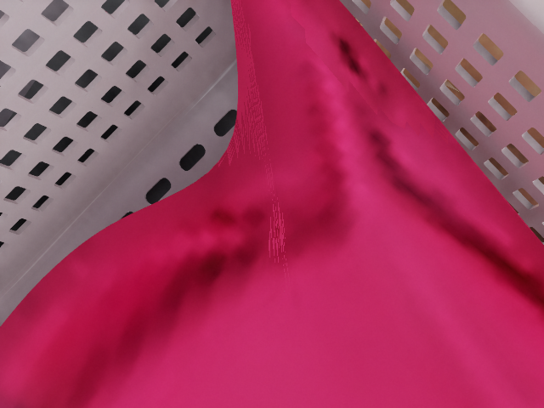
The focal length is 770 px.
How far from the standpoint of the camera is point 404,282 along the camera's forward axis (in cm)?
16.9

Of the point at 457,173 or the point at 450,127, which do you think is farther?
the point at 450,127

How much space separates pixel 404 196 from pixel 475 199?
0.02 meters

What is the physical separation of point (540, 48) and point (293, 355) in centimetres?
8.1

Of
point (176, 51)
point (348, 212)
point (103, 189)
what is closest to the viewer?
point (348, 212)

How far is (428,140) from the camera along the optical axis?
178 millimetres

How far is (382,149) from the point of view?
0.554ft

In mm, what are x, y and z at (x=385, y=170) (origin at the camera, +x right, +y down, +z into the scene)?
(25, -7, 169)

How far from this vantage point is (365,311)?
0.17 metres

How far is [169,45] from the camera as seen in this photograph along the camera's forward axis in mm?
226

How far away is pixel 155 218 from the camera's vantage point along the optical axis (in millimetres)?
187

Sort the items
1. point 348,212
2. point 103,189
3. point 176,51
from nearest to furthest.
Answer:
point 348,212
point 176,51
point 103,189

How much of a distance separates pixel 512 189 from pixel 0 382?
135mm

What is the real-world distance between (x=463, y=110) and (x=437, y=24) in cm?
2.8

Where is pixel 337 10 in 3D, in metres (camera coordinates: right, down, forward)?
(0.015, -0.044, 0.178)

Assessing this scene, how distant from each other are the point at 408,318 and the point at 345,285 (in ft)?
0.05

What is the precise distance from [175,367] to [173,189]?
0.09m

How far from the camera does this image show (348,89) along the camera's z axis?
16.7 cm

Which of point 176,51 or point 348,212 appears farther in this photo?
point 176,51

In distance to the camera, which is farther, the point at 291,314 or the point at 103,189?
the point at 103,189

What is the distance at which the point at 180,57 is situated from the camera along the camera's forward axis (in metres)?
0.26

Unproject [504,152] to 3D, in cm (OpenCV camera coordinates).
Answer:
(5.6, -1.2, 18.6)

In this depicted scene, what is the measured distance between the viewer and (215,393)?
0.17m
